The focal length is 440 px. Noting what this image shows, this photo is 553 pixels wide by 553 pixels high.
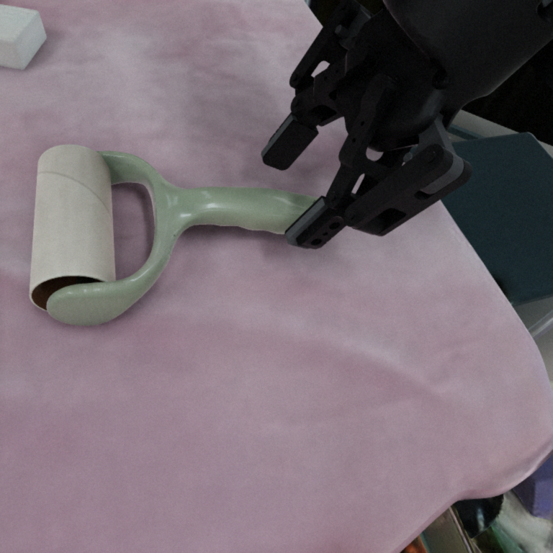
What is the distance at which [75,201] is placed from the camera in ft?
0.834

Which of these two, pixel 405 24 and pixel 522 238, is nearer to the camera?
pixel 405 24

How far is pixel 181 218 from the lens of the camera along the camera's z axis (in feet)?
0.862

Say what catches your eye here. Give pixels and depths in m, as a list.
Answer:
- paper roll [68, 197]: 0.254 m

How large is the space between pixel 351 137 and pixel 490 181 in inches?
26.18

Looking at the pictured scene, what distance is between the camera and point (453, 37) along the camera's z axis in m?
0.180

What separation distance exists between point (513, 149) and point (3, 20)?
83.3 centimetres

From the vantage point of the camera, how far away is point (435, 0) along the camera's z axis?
17.7 cm

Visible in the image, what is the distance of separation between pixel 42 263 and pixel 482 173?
30.39 inches

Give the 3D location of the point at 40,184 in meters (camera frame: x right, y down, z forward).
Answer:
(-0.142, -0.055, 0.265)

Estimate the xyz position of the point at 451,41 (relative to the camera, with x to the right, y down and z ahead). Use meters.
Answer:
(0.072, -0.097, 0.181)

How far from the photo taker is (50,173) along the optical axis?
264mm

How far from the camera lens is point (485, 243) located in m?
0.705

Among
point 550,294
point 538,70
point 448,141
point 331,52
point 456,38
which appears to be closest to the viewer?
point 456,38

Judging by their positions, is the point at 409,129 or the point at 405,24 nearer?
the point at 405,24

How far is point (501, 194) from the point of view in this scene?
771 millimetres

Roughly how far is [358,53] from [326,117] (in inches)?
2.22

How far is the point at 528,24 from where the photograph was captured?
6.90 inches
